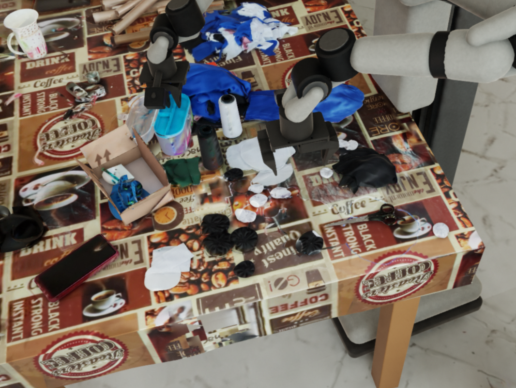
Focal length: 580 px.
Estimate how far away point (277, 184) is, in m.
1.262
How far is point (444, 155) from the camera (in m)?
1.539
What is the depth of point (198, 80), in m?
1.379
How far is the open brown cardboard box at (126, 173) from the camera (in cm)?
128.7
